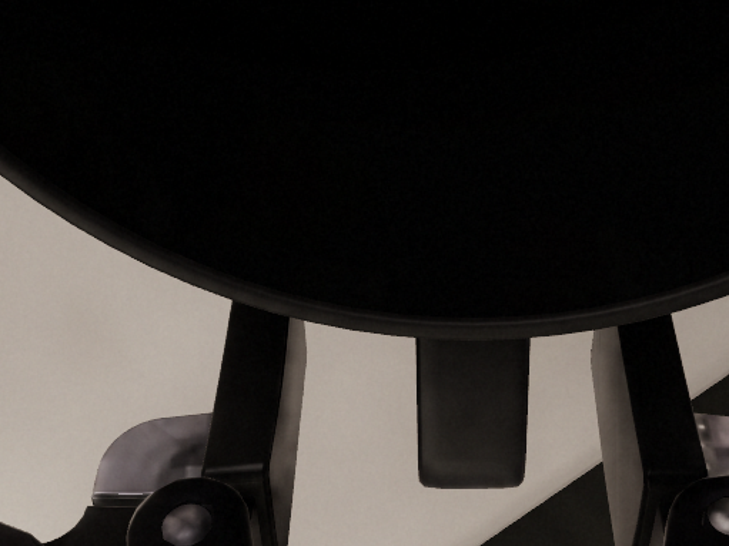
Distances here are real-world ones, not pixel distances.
As the crow flies, the spot at pixel 692,464 to the spot at pixel 258,448 is 46 millimetres.
Seen from the camera, of the spot at pixel 547,106 and the spot at pixel 258,448 the further one is the spot at pixel 547,106.
Measured from the camera, the spot at pixel 127,116 is 126 millimetres away.
The camera sees the spot at pixel 692,464 at a depth of 118 millimetres.
The camera depth at the spot at pixel 608,218 is 126 millimetres.
Comparing how far the spot at pixel 675,506 and the spot at pixel 719,70 are from the camera, the farther is the spot at pixel 719,70.
The spot at pixel 719,70 and the spot at pixel 547,106 are 24 millimetres apart.
